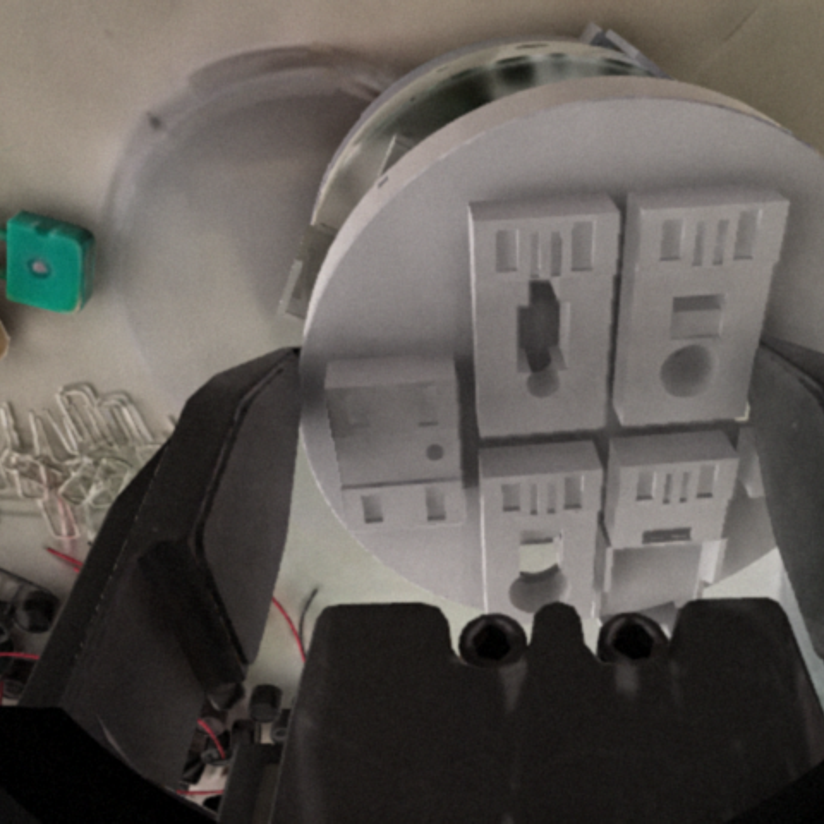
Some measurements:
For alignment with the green plug at [35, 273], is a left correction of the hand required? Return a boolean.
True
How far ahead of the fingertips is the green plug at [35, 273], measured along the gripper's pointing direction, in centimetres? Roughly is fine.
About 5 cm
